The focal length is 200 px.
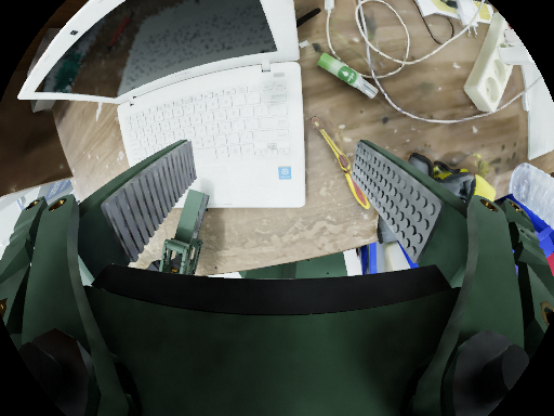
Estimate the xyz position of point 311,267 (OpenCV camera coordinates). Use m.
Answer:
(0.163, 0.282, 0.940)

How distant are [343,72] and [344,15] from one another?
9.4 centimetres

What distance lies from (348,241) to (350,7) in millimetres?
369

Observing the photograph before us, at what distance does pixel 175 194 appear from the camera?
8.3 cm

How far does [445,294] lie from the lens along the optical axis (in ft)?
0.062

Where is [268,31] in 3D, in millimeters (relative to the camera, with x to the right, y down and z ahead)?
(-7, -158, 136)

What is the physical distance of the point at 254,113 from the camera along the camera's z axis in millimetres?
235

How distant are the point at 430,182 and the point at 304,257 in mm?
327

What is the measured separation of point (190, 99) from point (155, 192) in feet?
0.749

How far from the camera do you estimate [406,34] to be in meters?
0.169

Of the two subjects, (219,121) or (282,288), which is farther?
(219,121)

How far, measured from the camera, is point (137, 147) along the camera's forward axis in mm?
274

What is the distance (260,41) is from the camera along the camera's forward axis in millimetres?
154

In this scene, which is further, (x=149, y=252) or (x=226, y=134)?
(x=149, y=252)

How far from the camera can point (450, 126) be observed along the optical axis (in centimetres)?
21.7

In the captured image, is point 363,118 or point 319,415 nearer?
point 319,415

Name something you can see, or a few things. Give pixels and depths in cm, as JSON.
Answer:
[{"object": "green tube", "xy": [330, 65], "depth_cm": 20.1}, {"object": "cream power strip", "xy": [473, 87], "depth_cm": 15.8}]

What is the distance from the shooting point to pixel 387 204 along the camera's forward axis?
69 mm
